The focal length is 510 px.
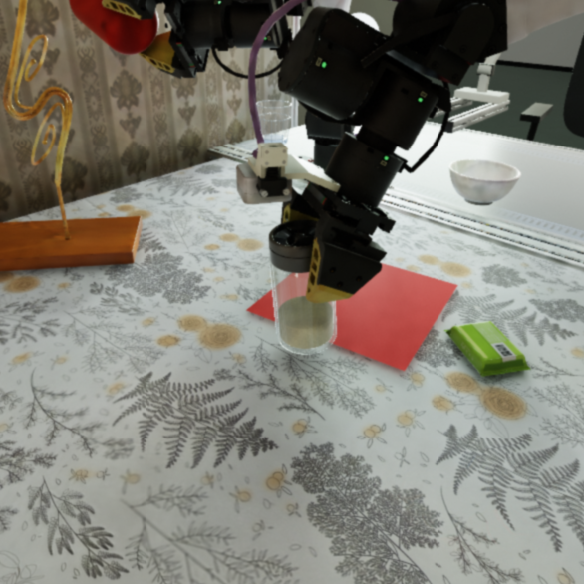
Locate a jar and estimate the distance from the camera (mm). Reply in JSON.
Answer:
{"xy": [299, 321], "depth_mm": 477}

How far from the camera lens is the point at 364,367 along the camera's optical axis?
1.718ft

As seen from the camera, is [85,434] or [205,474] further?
[85,434]

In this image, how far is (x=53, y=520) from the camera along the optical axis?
0.376 meters

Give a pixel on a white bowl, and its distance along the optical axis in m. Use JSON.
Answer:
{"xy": [481, 190], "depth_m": 0.840}

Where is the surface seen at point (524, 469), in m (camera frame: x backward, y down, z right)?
(-0.422, 0.143, 0.188)

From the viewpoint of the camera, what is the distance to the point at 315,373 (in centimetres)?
51.5

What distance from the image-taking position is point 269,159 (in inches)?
15.13

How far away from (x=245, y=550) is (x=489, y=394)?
27.0 centimetres

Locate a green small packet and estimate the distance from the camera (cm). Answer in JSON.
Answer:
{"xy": [480, 345], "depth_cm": 52.8}

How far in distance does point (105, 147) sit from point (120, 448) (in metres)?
0.704

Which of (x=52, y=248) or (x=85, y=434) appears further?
(x=52, y=248)

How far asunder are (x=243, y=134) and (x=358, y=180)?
2.869 ft

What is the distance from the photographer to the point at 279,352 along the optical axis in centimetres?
54.1

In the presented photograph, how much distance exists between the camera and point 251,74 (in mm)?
432

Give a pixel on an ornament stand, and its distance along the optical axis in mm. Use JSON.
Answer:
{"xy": [120, 244], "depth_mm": 702}

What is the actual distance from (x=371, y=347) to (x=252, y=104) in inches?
10.86

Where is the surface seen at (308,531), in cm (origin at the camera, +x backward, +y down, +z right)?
(-37.4, 17.0, 1.2)

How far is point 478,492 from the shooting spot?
404 millimetres

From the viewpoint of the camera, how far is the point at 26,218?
81.4cm

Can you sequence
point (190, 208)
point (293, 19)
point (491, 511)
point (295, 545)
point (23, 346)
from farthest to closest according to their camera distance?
1. point (293, 19)
2. point (190, 208)
3. point (23, 346)
4. point (491, 511)
5. point (295, 545)
